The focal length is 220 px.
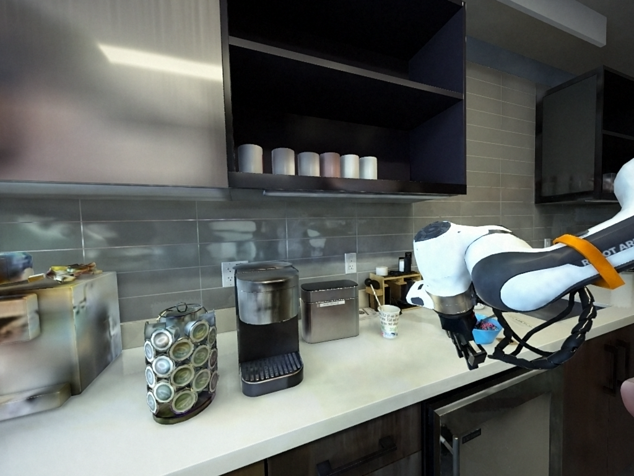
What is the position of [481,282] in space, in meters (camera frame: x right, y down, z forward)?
(0.252, 0.068, 0.336)

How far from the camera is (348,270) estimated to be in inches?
47.60

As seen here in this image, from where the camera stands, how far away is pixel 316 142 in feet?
3.628

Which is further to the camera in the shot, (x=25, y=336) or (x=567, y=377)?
(x=567, y=377)

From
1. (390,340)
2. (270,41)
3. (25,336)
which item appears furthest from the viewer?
(270,41)

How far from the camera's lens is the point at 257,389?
602 mm

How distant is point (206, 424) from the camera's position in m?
0.521

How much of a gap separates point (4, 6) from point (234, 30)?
70.1 cm

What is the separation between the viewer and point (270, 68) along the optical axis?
761mm

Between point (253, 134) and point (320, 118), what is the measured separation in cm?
35.1

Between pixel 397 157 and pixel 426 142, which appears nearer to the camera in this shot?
pixel 426 142

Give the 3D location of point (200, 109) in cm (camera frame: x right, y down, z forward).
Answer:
(-33.6, -37.2, 63.4)

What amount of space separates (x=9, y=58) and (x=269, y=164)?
2.360 feet

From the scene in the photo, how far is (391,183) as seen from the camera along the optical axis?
0.866 meters

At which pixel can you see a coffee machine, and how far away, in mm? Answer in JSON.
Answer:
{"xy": [280, 304], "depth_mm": 601}

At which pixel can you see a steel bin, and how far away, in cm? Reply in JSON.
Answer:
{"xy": [325, 318], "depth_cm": 88.1}

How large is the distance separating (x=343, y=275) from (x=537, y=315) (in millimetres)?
1359

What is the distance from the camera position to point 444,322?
18.69 inches

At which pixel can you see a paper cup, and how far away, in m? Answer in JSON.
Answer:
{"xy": [389, 318], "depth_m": 0.881}

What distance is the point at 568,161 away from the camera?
1.555 m
